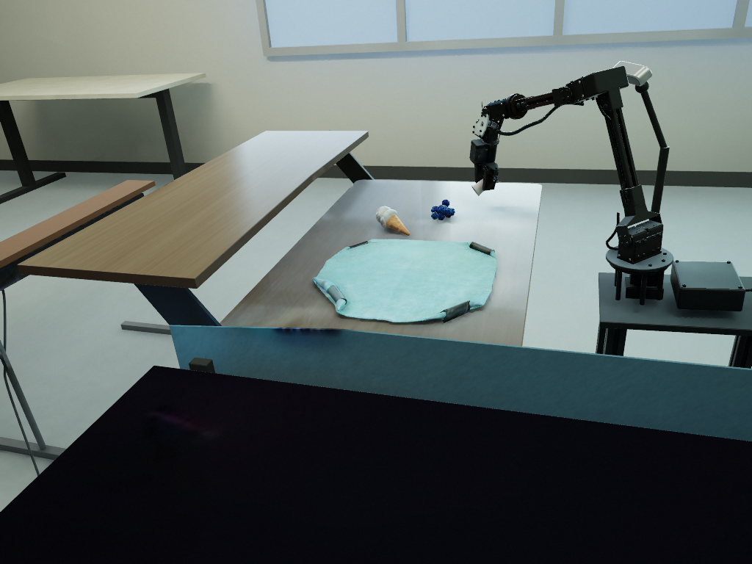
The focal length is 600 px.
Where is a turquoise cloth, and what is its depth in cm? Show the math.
Location: (466, 282)
Endpoints: (312, 278), (492, 282)
Span in the image = √((492 - 312)² + (282 - 278)²) = 180 px
Real span ≈ 30.7 cm
Depth = focal length · real span / span in the image = 600 · 30.7 / 180 = 102.3 cm
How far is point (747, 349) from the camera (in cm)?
110.3
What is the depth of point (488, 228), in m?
1.229
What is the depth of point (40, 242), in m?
1.723
